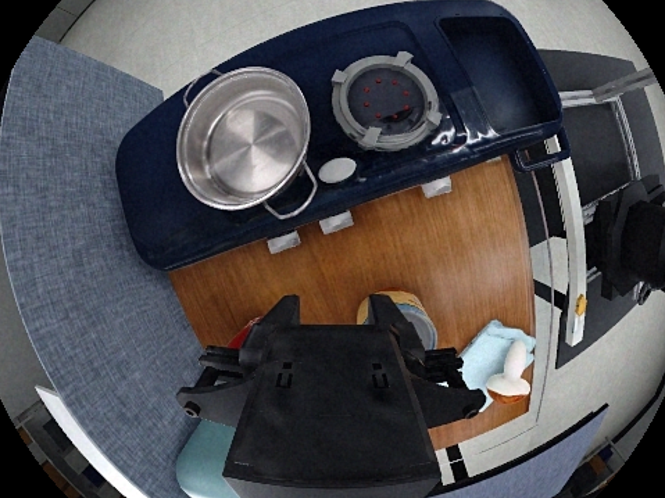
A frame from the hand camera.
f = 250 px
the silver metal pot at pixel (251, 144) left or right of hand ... Left
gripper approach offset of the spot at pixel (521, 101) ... 101mm
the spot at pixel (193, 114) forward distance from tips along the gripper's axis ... 56mm
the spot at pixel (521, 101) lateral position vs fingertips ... Right by 198mm
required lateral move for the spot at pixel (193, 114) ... Left
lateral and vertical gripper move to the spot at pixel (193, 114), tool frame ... Left by 102mm and up by 122mm
